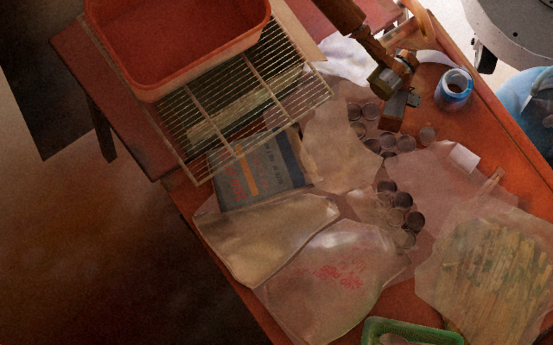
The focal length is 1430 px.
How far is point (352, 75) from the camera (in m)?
3.010
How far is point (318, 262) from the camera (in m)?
2.870
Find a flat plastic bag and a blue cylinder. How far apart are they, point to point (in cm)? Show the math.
Flat plastic bag: pixel (437, 189), depth ≈ 296.6 cm
Blue cylinder: pixel (465, 82), depth ≈ 301.0 cm
Difference across the image ≈ 23.4 cm
Depth difference = 301.0 - 296.6 = 4.4 cm
Straight-line distance = √(difference across the image² + depth difference²) = √(23.4² + 4.4²) = 23.8 cm
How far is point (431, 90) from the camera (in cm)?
305.3
